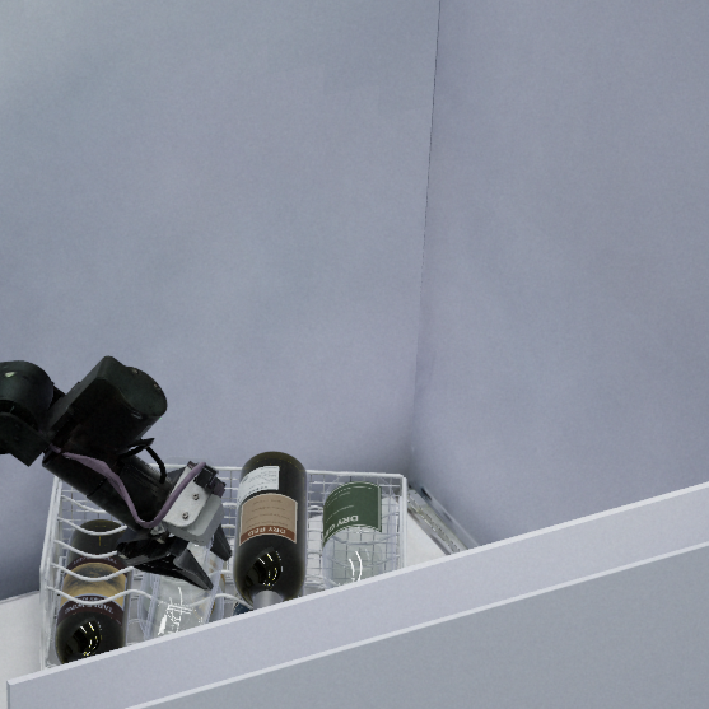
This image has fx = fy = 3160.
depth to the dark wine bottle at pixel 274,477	3.29 m
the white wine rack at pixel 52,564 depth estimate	3.24 m
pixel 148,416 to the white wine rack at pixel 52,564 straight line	0.51 m
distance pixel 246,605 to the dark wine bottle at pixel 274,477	0.15 m
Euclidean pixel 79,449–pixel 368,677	0.94 m
